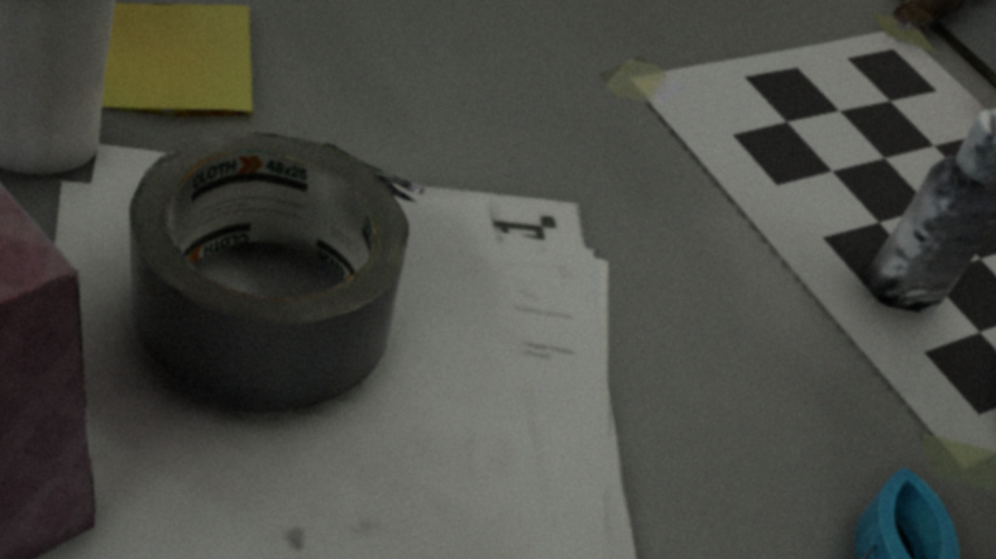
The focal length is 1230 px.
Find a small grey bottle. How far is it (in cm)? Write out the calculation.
Location: (967, 215)
Edges: (894, 307), (974, 178)
Span in the image = √((974 − 894)² + (307 − 178)²) = 152 px
Actual span ≈ 7.5 cm
Depth = focal length × actual span / span in the image = 1230 × 7.5 / 152 = 60.7 cm
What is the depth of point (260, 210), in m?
0.500
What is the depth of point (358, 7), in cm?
64.3
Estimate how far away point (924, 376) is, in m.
0.577
